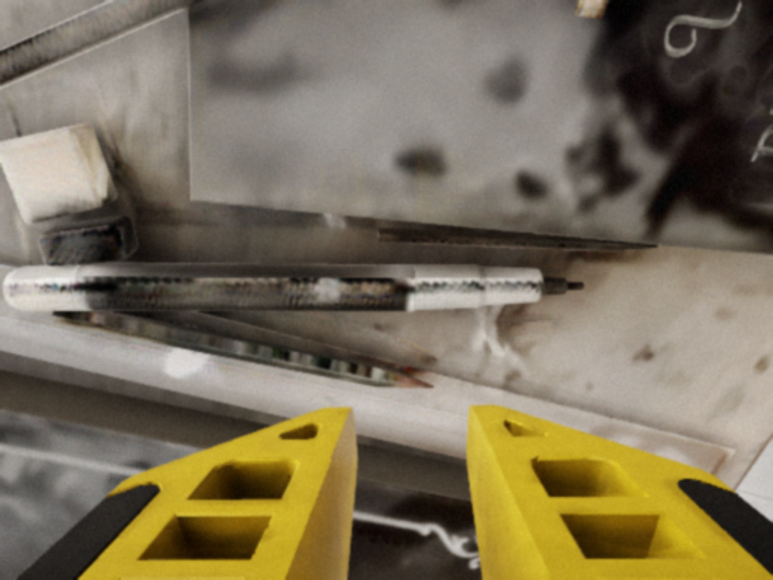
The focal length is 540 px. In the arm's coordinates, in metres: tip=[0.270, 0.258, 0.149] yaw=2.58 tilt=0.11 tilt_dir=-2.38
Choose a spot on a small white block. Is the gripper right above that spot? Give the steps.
Small white block: at (62, 182)
Spot straight below the gripper: (401, 298)
Offset right in the picture ≈ -0.085 m
Offset up in the picture ≈ 0.034 m
Picture right, in the arm's axes = (cos(yaw), sin(yaw)) = (cos(2.58), sin(2.58)) = (-0.846, 0.533)
Picture up, in the arm's axes = (-sin(yaw), cos(yaw)) = (-0.533, -0.846)
Move = offset right × picture right + offset up × picture up = -0.085 × (-0.846, 0.533) + 0.034 × (-0.533, -0.846) = (0.054, -0.074) m
Goal = tip + move = (0.270, 0.258) + (0.054, -0.074) = (0.324, 0.184) m
Distance to move = √(0.054² + (-0.074)²) = 0.092 m
Lined up (within 0.02 m)? 0.092 ≥ 0.02, so no
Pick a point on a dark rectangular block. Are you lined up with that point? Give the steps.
Dark rectangular block: at (106, 237)
Spot straight below the gripper: (401, 298)
Offset right in the picture ≈ -0.077 m
Offset up in the picture ≈ 0.020 m
Picture right, in the arm's axes = (cos(yaw), sin(yaw)) = (cos(2.58), sin(2.58)) = (-0.846, 0.533)
Picture up, in the arm's axes = (-sin(yaw), cos(yaw)) = (-0.533, -0.846)
Move = offset right × picture right + offset up × picture up = -0.077 × (-0.846, 0.533) + 0.020 × (-0.533, -0.846) = (0.054, -0.058) m
Goal = tip + move = (0.270, 0.258) + (0.054, -0.058) = (0.324, 0.200) m
Distance to move = √(0.054² + (-0.058)²) = 0.079 m
Lined up (within 0.02 m)? 0.079 ≥ 0.02, so no
